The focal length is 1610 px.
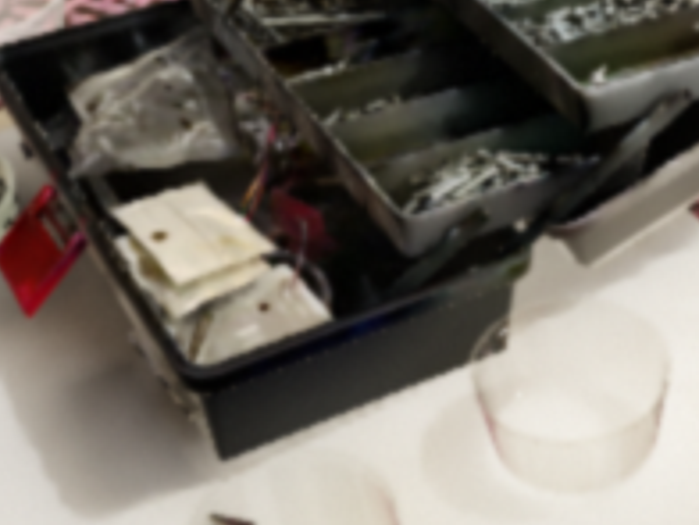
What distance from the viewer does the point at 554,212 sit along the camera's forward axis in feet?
2.548

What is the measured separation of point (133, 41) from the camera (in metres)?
0.975

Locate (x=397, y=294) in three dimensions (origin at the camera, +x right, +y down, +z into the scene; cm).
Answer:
(2.3, 1.5, 76.2)

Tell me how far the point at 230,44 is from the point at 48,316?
0.178 m

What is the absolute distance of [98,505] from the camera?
30.64 inches

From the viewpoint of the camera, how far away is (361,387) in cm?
78.1

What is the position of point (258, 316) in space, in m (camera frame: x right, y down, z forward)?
(-0.043, 0.026, 0.794)

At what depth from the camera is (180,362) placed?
2.388 ft

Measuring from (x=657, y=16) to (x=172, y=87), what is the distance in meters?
0.273

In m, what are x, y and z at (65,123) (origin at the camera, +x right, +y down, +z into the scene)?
(-0.162, -0.081, 0.965)

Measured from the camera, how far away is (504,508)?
0.739 m

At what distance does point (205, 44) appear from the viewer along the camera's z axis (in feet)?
3.147

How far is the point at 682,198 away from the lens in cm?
80.7

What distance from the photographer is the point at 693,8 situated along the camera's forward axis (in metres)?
0.818
